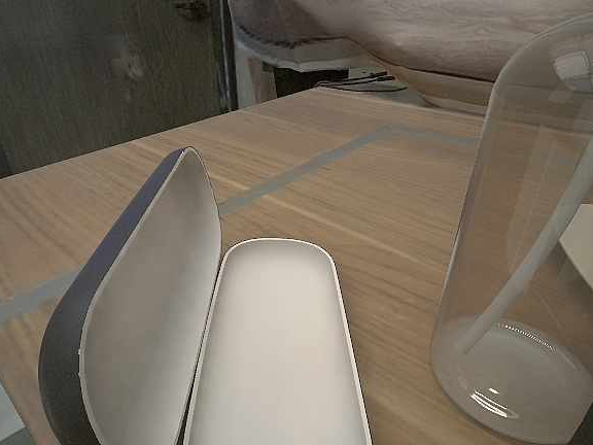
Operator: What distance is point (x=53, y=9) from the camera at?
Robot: 1.414 metres
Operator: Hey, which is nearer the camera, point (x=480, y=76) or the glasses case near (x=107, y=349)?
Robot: the glasses case near (x=107, y=349)
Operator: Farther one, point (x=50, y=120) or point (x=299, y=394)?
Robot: point (x=50, y=120)
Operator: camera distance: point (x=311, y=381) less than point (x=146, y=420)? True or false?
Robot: false
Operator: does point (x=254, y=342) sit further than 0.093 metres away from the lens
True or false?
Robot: true
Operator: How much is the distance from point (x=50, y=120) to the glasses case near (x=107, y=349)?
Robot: 1.722 metres
